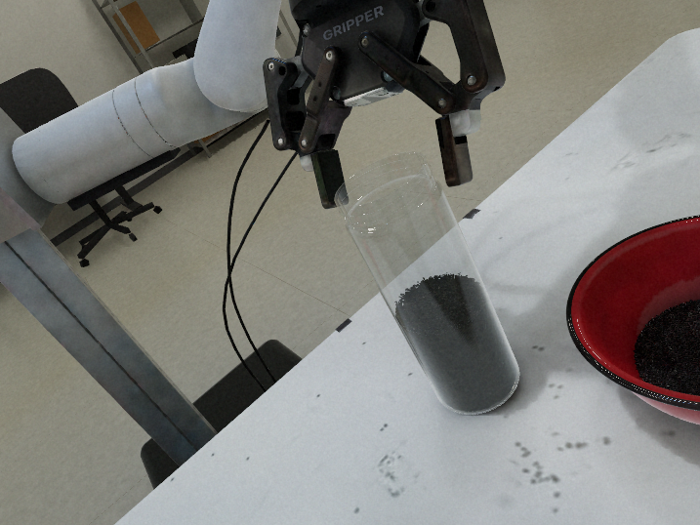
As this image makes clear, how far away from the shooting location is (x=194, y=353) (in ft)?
5.860

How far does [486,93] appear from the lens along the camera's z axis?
0.277 m

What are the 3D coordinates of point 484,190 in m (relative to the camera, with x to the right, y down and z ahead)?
(0.458, -0.244, 1.788)

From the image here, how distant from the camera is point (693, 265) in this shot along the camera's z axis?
35.3cm

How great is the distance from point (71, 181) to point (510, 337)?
0.528m

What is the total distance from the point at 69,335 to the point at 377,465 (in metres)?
0.584

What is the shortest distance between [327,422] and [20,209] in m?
0.439

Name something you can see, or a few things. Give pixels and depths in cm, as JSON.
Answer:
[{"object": "red bowl", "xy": [688, 243], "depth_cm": 34.9}, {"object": "clear jar", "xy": [444, 296], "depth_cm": 31.9}]

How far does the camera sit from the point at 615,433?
1.041 feet

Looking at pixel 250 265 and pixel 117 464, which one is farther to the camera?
pixel 250 265

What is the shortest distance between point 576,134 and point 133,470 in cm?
136.6

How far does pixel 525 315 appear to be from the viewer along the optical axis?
1.414ft

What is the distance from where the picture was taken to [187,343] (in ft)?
6.143

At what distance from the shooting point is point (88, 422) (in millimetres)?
1739

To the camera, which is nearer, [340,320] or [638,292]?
[638,292]

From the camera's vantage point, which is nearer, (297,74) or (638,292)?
(297,74)

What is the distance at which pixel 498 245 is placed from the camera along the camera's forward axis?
52.8cm

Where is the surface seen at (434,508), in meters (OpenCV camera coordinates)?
(0.053, 0.154, 0.330)
